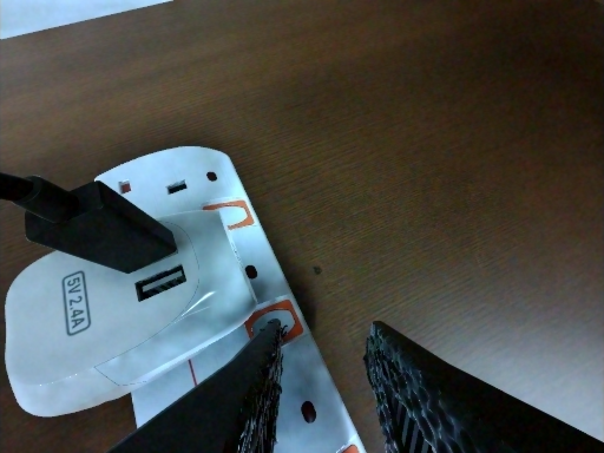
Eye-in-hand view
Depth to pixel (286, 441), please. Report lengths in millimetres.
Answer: 85 millimetres
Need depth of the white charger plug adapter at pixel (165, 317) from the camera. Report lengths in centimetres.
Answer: 7.0 centimetres
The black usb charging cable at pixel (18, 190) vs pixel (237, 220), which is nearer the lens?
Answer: the black usb charging cable at pixel (18, 190)
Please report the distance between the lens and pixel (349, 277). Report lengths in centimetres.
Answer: 13.4 centimetres
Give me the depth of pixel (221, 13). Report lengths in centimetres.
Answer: 23.8 centimetres
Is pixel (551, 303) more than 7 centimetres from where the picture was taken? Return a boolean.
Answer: true
